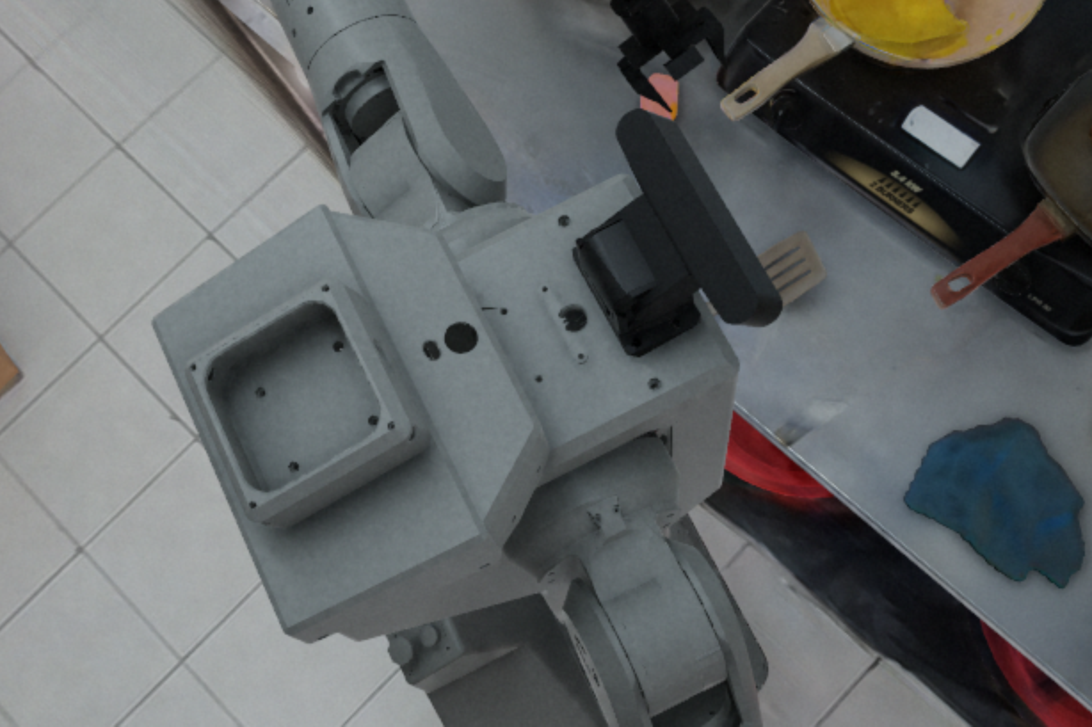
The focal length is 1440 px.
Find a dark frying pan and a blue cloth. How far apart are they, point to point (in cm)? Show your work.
Dark frying pan: pixel (1066, 128), depth: about 174.8 cm
Blue cloth: pixel (1030, 498), depth: about 170.6 cm
Difference in the image plane: about 44.7 cm
Depth difference = 174.8 - 170.6 = 4.2 cm
Straight-line distance = sqrt(difference in the image plane^2 + depth difference^2) = sqrt(44.7^2 + 4.2^2) = 44.9 cm
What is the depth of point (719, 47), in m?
1.788
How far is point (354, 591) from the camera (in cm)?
96.8
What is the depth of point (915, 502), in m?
1.765
